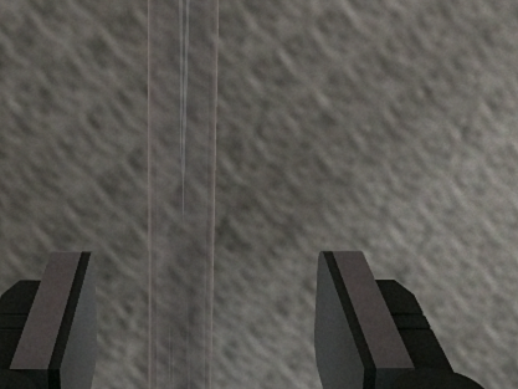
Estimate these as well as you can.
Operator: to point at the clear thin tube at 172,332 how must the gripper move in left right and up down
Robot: Left by 6 millimeters / down by 18 millimeters.
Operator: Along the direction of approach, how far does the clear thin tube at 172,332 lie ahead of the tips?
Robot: 25 millimeters.
